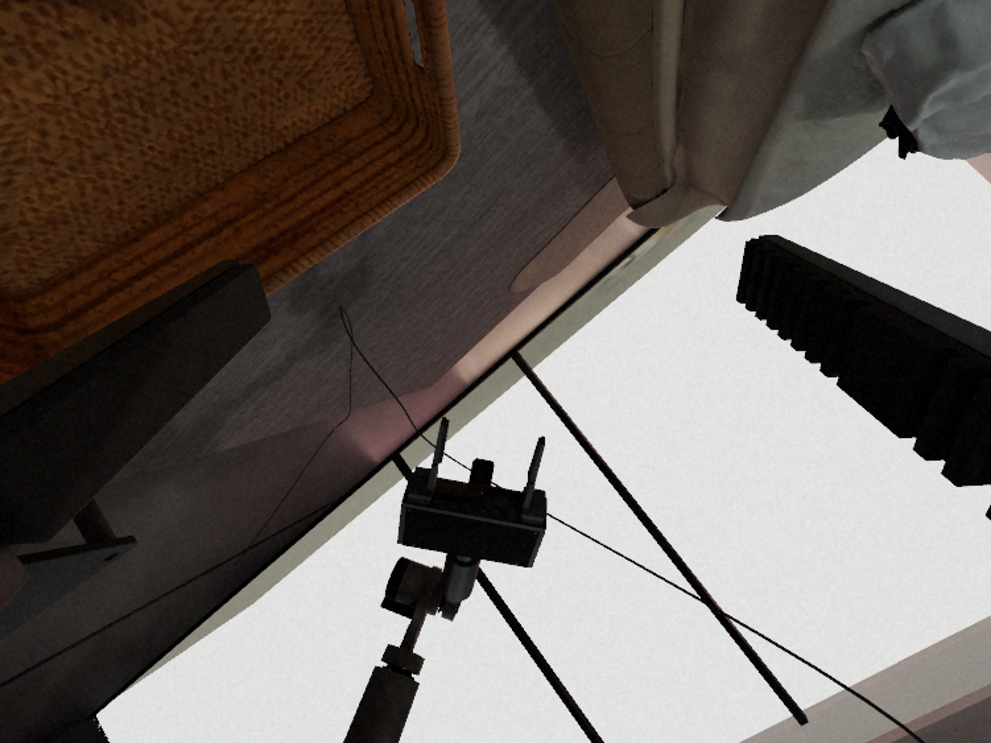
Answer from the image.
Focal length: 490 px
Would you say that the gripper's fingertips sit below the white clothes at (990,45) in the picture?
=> yes
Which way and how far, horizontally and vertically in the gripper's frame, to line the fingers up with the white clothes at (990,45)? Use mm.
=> right 323 and up 62
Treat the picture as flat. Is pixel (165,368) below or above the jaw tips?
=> below
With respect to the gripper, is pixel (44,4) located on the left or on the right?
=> left
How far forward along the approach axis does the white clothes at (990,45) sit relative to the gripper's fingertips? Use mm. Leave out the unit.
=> 266
